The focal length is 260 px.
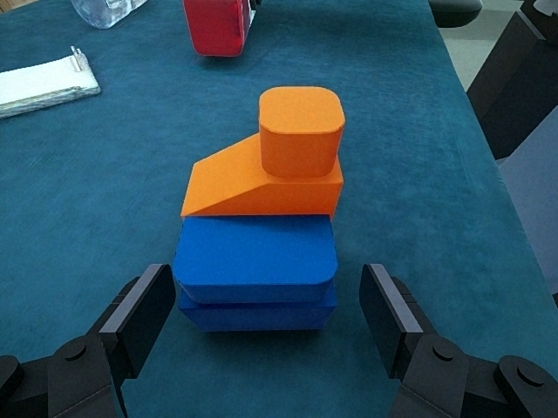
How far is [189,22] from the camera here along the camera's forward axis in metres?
0.28

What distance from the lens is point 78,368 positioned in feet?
0.22

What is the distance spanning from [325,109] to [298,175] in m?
0.02

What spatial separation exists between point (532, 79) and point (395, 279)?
1.778ft

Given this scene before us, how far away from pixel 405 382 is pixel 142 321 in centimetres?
8.4

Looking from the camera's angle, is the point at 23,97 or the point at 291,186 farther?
the point at 23,97

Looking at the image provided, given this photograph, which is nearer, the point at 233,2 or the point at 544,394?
the point at 544,394

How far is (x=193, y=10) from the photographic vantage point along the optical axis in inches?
10.59

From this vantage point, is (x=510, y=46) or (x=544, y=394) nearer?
(x=544, y=394)

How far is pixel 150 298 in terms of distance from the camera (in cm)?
9.5

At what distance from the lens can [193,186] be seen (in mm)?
112

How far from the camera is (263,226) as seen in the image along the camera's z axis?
0.10m

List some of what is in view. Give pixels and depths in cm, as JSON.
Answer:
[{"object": "blue block", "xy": [267, 259], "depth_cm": 9.3}, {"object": "orange block", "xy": [297, 126], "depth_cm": 7.8}, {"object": "white flat tray", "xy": [64, 79], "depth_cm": 27.6}]

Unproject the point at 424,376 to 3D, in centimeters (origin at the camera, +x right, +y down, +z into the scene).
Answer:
(3.6, 4.2, 6.4)

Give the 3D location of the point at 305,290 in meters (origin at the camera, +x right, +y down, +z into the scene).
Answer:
(0.010, 0.029, 0.092)

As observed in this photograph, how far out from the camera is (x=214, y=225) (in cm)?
10.2

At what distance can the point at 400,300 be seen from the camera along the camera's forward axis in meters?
0.09

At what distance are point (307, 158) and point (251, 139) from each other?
36 millimetres
